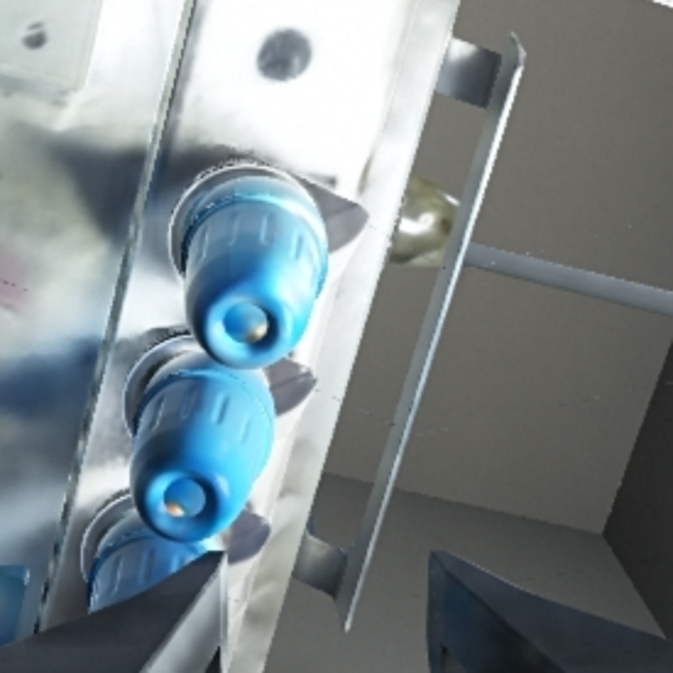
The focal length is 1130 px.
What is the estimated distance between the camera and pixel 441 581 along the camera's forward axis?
147 millimetres

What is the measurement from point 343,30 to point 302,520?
0.310 feet

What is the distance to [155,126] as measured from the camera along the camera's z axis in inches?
7.28

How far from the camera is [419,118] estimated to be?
19.7cm

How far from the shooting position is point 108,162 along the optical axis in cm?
18.1

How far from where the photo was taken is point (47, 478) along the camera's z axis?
0.655 ft

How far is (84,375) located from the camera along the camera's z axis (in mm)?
194

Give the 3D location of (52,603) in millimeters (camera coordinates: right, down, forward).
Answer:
(-52, 48, 208)

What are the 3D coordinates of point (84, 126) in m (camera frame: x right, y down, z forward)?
(-0.040, -0.034, 0.176)

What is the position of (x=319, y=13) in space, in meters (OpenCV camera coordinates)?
(-0.003, -0.052, 0.179)

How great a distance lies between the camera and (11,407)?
0.19 m

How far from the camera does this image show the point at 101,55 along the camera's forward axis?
173 millimetres

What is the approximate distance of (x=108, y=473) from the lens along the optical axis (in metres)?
0.20

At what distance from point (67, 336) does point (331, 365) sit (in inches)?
1.95
